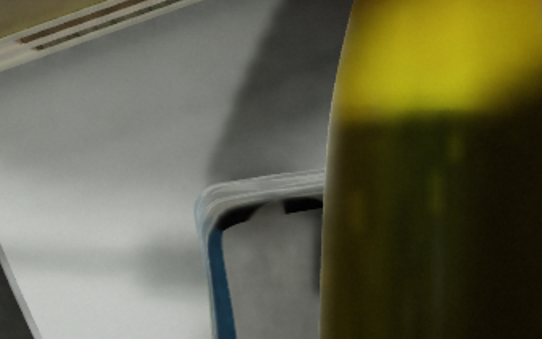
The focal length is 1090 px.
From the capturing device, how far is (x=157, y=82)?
0.951ft

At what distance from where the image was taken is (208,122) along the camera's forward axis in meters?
0.29

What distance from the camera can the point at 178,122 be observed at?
0.952ft

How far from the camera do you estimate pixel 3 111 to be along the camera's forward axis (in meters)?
0.29

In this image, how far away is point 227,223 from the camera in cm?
20.9

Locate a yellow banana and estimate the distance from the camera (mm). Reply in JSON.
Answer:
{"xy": [462, 275], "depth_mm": 142}

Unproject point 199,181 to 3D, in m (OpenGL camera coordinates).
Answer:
(-0.019, -0.003, -0.291)

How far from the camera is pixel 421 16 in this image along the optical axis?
0.15 m

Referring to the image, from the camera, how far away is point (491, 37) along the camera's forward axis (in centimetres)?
14.9

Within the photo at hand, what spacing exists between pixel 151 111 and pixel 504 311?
0.16 m

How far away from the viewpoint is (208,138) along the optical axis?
0.29 meters

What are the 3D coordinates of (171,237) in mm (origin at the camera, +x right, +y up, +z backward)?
(-27, -18, -291)
